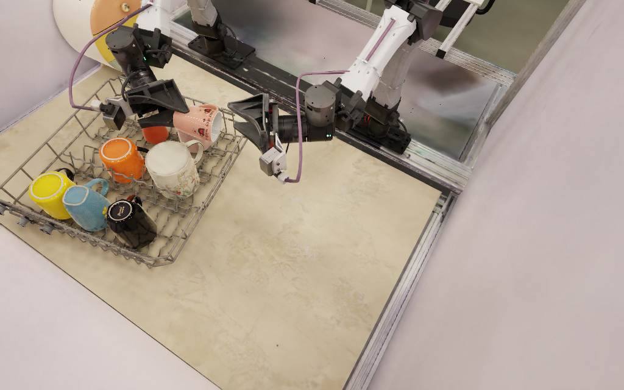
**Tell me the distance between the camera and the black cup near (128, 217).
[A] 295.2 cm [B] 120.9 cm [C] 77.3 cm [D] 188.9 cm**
C

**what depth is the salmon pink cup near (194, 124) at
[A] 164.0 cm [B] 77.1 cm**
B

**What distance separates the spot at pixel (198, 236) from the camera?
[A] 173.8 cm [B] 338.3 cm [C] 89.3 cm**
C

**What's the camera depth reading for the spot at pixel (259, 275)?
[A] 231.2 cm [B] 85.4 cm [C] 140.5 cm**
B

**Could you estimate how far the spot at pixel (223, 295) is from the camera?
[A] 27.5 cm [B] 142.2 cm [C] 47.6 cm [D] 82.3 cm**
D

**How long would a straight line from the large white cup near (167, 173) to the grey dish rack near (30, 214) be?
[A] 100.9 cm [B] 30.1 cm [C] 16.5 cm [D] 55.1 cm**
B

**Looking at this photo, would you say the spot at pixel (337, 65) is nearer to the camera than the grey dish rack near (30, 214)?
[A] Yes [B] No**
B

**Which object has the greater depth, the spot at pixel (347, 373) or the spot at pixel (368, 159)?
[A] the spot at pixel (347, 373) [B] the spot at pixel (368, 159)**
B

